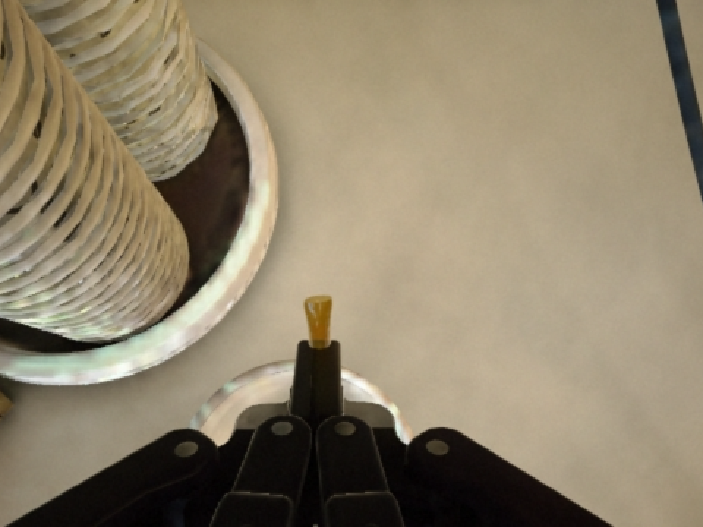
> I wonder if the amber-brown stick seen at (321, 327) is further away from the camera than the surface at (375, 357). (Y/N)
N
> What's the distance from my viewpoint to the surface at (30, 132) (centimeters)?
It's 13.2 cm away.
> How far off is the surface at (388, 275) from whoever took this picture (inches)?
12.7 in.
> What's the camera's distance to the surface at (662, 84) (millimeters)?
Around 370 mm.
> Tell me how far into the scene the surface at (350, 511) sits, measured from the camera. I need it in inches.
Depth: 3.3 in.
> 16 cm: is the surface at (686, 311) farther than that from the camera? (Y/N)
Y
